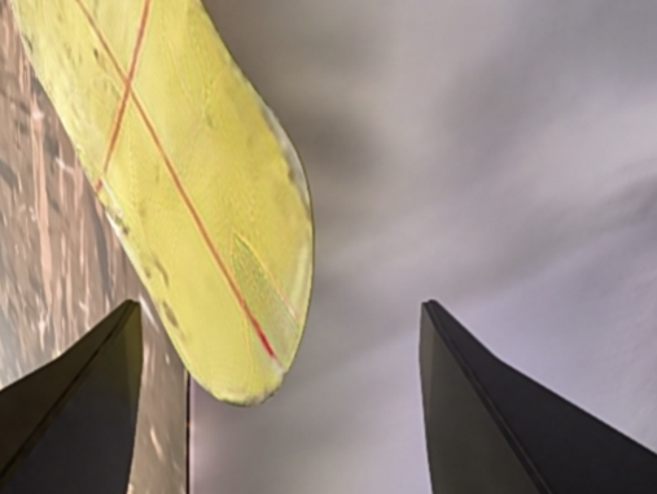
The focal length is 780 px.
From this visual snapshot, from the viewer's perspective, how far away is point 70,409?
103 mm

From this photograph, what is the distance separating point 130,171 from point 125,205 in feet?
0.038

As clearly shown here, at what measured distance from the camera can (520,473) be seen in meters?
0.090

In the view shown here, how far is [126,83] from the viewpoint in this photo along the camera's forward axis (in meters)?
0.200

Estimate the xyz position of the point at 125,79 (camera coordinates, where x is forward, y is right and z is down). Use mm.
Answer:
(200, -52, -43)

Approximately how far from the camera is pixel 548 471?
0.087 meters

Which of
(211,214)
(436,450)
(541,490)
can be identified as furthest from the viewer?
(211,214)

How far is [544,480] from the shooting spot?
8.6 cm

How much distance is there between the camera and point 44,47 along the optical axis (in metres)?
0.238

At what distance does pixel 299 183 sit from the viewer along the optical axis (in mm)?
143

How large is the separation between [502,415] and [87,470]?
0.193 ft

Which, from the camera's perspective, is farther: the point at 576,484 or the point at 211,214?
the point at 211,214

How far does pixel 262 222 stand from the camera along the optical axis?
0.515 feet

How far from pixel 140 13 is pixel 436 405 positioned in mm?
115

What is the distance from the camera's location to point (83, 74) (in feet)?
0.722

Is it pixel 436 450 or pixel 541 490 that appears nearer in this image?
pixel 541 490

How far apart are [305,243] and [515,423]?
6.0cm

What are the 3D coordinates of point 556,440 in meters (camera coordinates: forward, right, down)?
(0.094, 0.027, 0.023)

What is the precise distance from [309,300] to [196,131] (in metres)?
0.049

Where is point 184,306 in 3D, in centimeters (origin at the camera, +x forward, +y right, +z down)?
(19.8, -3.7, 1.5)

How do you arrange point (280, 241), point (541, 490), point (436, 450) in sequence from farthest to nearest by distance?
1. point (280, 241)
2. point (436, 450)
3. point (541, 490)

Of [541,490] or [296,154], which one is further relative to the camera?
[296,154]

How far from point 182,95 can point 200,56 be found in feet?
0.046
